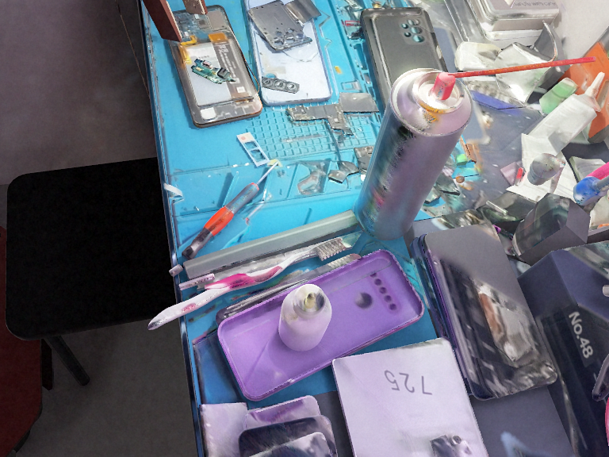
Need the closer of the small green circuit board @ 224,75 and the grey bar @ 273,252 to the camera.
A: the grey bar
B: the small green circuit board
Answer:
A: the grey bar
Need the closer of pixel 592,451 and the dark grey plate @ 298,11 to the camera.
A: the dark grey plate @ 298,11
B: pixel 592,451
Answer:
B: pixel 592,451
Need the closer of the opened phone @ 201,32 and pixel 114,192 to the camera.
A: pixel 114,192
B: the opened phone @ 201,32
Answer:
B: the opened phone @ 201,32
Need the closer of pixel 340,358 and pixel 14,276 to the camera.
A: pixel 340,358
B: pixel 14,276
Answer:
A: pixel 340,358
